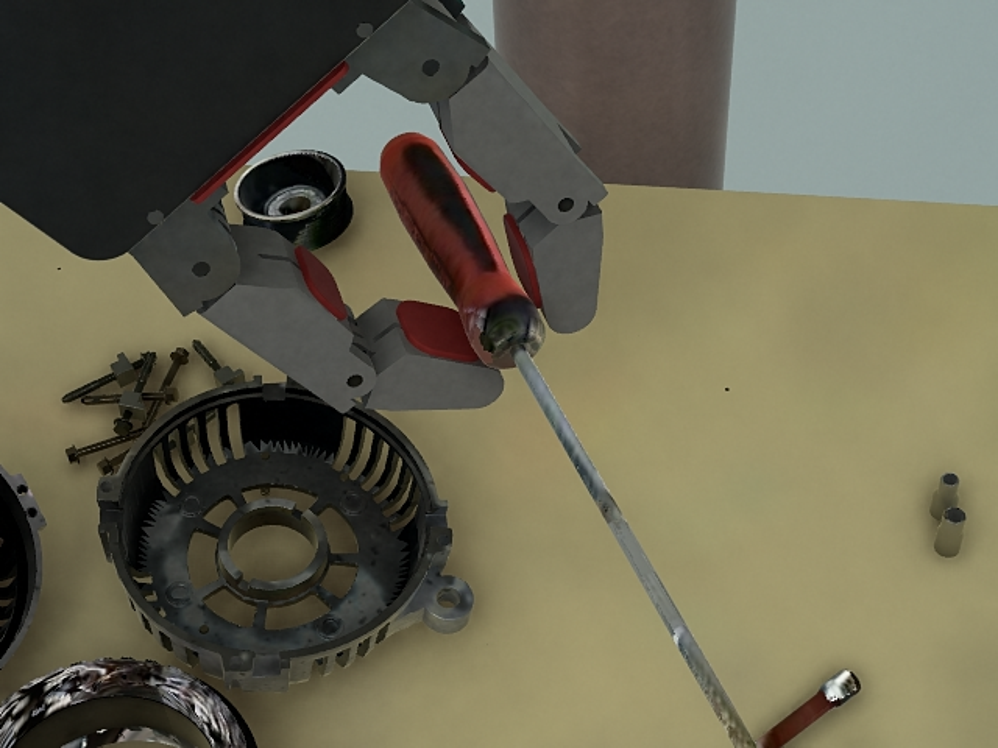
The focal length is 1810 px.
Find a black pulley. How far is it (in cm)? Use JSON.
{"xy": [272, 208], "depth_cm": 98.0}
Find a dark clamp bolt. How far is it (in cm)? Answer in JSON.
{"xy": [131, 399], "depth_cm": 89.0}
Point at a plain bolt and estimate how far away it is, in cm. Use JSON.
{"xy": [80, 452], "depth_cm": 88.3}
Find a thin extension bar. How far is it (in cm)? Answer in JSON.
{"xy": [778, 737], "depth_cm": 76.3}
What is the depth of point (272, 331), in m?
0.61
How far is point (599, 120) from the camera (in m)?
1.14
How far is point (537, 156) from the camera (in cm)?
60.1
